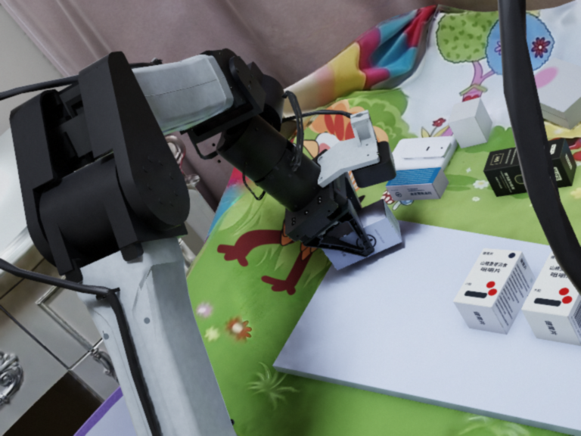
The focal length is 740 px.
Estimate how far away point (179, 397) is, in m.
0.46
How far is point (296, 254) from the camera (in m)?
0.92
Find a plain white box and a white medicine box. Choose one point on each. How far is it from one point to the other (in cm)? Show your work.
Plain white box: at (476, 129), depth ≈ 90.0 cm
White medicine box: at (498, 273), depth ≈ 65.9 cm
Difference across the image ≈ 16.2 cm
Depth difference = 90.0 − 65.9 = 24.1 cm
Straight-line distance = √(difference across the image² + depth difference²) = √(16.2² + 24.1²) = 29.0 cm
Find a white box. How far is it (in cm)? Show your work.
Location: (374, 222)
Edges: (367, 205), (386, 248)
Apparent size = √((386 − 367)² + (248 − 205)²) = 47 px
Actual size ≈ 5.2 cm
Depth = focal length × actual size ÷ apparent size = 740 × 5.2 ÷ 47 = 81.9 cm
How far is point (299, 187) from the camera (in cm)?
76.0
